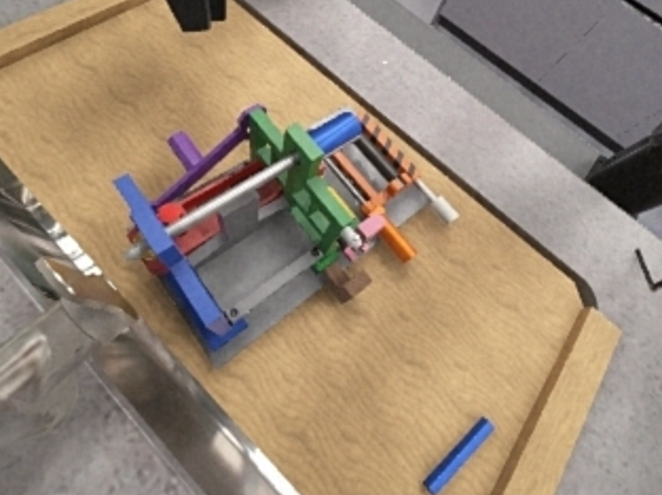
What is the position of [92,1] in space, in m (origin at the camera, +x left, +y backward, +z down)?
(0.274, -0.343, -0.283)

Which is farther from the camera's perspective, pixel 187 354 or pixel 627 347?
pixel 627 347

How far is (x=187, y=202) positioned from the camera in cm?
25.7

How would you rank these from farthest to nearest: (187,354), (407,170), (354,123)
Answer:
(407,170) > (187,354) > (354,123)

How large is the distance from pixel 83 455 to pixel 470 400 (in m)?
0.299

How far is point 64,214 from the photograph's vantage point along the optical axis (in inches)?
11.44

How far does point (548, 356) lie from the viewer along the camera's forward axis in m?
0.349

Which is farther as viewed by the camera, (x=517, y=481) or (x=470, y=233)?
(x=470, y=233)

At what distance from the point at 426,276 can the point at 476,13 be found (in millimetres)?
1638

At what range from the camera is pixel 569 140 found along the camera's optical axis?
52.9cm

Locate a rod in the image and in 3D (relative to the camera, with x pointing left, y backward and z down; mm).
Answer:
[225,199], at (64, -197, -31)

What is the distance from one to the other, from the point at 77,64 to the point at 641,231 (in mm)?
653

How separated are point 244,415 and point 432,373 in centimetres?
16.2

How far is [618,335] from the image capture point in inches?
14.03

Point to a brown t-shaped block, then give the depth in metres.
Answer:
[347, 290], 0.275 metres

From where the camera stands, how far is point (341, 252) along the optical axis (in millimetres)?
326

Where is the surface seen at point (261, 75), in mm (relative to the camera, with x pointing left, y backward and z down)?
(84, -376, -206)

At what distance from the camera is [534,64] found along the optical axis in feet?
4.796

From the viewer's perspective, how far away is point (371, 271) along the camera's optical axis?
33.6 cm
